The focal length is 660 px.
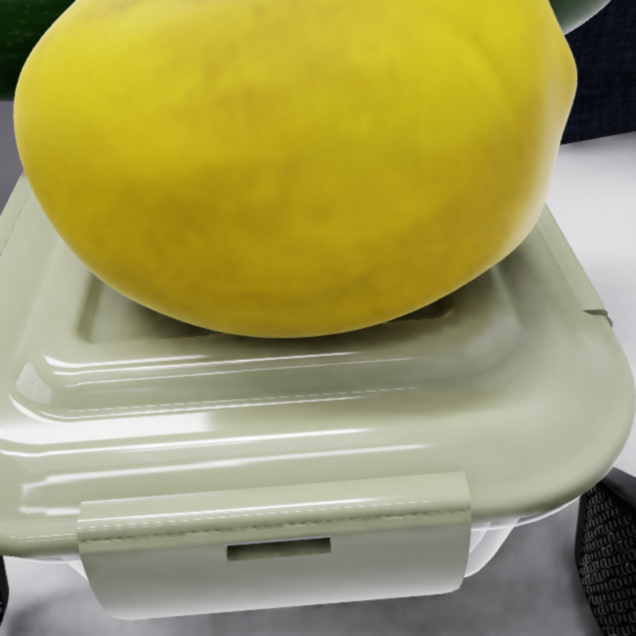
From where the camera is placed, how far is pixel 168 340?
88 millimetres

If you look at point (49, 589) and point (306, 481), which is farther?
point (49, 589)

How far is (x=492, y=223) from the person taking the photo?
0.240 feet

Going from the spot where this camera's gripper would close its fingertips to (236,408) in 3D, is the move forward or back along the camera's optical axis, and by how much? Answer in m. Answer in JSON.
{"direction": "back", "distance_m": 0.035}

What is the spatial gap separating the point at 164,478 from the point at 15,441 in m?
0.02

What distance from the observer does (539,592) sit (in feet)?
0.41

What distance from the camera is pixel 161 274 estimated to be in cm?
7.5

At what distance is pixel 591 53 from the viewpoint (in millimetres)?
228

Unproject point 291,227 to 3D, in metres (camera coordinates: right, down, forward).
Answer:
(-0.003, -0.010, 0.069)

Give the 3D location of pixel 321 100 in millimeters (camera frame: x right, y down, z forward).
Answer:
(0, -21, 64)

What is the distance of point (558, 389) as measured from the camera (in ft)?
0.28

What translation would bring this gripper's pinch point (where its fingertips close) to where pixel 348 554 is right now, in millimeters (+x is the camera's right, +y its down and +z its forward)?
(8, -11, -40)

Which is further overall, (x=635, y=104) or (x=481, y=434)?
(x=635, y=104)

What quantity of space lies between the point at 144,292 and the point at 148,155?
19 mm

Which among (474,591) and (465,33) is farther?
(474,591)

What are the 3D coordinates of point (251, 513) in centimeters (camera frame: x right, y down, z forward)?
(-0.8, 2.3, 7.6)

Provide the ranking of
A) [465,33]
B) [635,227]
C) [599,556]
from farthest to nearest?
[635,227], [599,556], [465,33]

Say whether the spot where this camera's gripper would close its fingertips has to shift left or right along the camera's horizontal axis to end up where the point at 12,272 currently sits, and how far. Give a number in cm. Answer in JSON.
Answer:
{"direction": "left", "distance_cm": 4.5}

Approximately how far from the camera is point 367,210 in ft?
0.22

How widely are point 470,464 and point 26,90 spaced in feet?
0.22

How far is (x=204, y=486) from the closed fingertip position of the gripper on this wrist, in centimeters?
4.5

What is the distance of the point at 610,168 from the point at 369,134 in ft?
0.64

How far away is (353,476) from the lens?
3.11 inches

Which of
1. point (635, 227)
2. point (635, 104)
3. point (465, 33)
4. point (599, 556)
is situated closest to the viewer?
point (465, 33)

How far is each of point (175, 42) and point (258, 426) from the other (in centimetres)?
4.5

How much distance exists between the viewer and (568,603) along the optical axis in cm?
12.2

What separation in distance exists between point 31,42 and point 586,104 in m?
0.19
